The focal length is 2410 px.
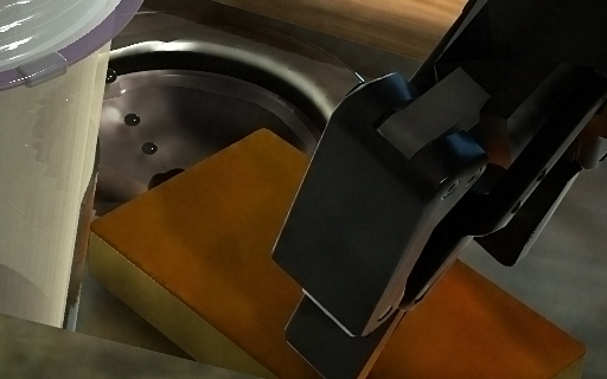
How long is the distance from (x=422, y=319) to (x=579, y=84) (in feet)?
0.374

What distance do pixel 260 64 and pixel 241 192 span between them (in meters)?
0.096

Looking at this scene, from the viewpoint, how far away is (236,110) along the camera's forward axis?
723 mm

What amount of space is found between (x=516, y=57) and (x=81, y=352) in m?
0.139

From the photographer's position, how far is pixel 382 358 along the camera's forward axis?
0.589 metres

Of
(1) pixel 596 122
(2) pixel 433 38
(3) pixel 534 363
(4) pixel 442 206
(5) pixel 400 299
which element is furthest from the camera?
(2) pixel 433 38

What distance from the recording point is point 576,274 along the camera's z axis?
652 mm

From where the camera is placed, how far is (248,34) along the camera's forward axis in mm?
730

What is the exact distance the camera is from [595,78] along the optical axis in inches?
19.93

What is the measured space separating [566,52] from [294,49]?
9.97 inches

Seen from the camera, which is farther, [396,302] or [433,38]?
[433,38]

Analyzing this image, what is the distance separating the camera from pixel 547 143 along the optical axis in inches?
20.02

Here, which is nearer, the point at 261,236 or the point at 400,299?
the point at 400,299

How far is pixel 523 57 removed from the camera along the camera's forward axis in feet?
1.585

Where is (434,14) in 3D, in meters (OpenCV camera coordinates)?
(0.038, -0.051, 0.699)

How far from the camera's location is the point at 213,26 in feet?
2.400

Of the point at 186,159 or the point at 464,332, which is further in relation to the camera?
the point at 186,159

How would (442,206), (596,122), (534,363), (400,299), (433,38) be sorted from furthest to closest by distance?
(433,38) > (534,363) > (596,122) > (400,299) > (442,206)

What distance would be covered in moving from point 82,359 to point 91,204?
6.11 inches

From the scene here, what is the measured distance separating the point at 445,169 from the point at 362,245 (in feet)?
0.099

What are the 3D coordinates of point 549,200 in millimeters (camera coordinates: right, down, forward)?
(60, 3, 588)

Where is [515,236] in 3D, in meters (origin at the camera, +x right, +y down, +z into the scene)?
(0.053, 0.012, 0.601)

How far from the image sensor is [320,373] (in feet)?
1.849
